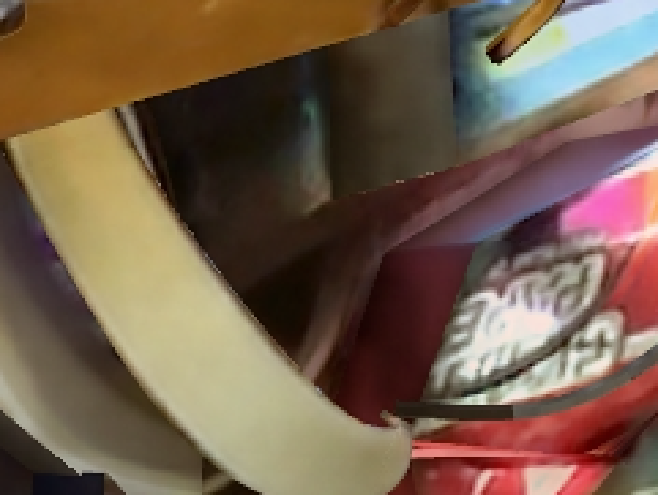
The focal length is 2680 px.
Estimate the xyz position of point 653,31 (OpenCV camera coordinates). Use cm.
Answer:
(9.2, -6.1, 76.1)

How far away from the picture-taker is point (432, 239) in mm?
865

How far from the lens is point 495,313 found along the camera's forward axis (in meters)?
0.829

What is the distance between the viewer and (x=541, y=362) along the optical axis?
839 millimetres

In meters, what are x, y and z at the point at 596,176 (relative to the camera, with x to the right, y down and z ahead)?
(0.083, -0.022, 0.834)

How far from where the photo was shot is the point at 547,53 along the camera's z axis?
2.497ft

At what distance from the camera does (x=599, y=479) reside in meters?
0.854

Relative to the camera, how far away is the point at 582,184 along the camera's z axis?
832 millimetres

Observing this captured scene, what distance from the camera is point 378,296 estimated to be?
0.880 meters

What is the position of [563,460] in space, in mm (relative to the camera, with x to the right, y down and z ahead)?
(74, 67, 847)

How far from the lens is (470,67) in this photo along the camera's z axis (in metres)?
0.763

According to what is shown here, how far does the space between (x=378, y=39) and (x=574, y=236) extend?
88 millimetres

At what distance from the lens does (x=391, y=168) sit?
0.814 m
